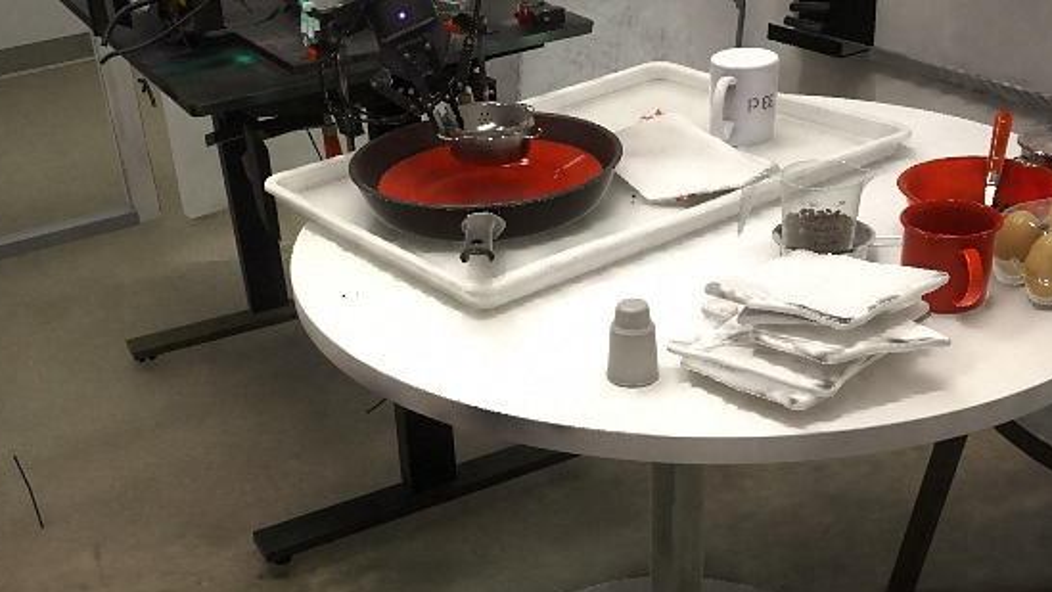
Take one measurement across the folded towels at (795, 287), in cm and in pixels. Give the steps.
Real span ≈ 18.5 cm
Opposite edges: (707, 284), (925, 293)
Span in the image = √((925 - 707)² + (293 - 284)²) = 218 px
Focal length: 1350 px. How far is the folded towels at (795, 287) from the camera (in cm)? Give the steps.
Distance from the camera = focal length · real span / span in the image = 1350 · 18.5 / 218 = 114.6 cm
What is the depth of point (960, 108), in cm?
239.3
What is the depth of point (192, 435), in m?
2.601
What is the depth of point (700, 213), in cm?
143.1
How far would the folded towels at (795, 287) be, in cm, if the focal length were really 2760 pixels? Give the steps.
Distance from the camera = focal length · real span / span in the image = 2760 · 18.5 / 218 = 234.2 cm
